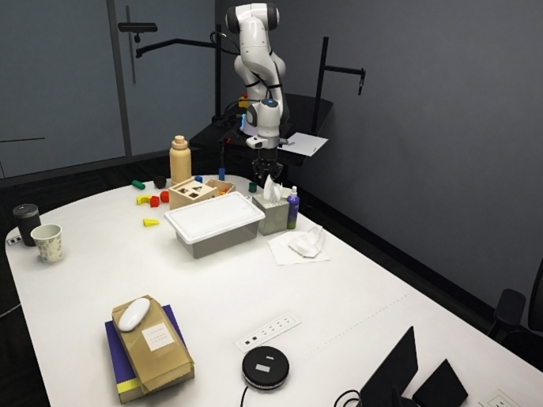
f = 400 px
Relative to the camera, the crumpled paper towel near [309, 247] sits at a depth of 1.5 m.
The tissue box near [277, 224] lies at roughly 1.6 m from the camera.
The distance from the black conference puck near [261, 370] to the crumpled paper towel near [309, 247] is 0.6 m.
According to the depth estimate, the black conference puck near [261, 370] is 1.0 m from the camera.
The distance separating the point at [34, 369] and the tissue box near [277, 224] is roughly 1.3 m.
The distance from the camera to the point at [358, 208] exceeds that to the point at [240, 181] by 0.9 m.
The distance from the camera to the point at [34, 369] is 1.8 m.
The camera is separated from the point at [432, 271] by 2.5 m.
